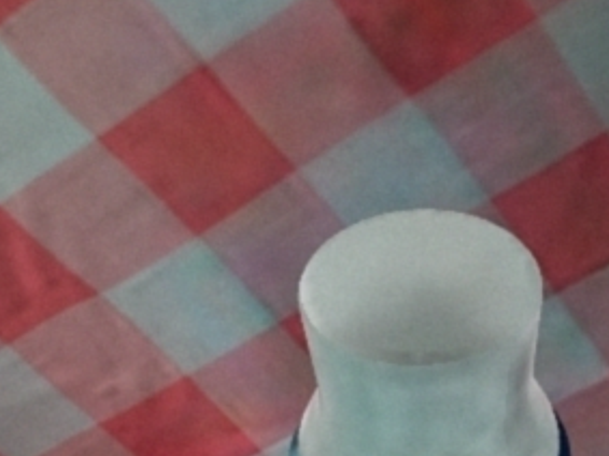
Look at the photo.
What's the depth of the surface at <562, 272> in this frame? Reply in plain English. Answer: The surface at <562, 272> is at a depth of 234 millimeters.
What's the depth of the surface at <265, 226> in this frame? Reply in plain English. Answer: The surface at <265, 226> is at a depth of 236 millimeters.
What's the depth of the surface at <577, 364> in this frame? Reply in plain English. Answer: The surface at <577, 364> is at a depth of 249 millimeters.
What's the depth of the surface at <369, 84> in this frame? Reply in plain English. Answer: The surface at <369, 84> is at a depth of 214 millimeters.
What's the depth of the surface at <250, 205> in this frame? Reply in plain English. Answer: The surface at <250, 205> is at a depth of 233 millimeters.
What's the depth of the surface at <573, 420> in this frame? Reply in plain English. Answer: The surface at <573, 420> is at a depth of 259 millimeters.
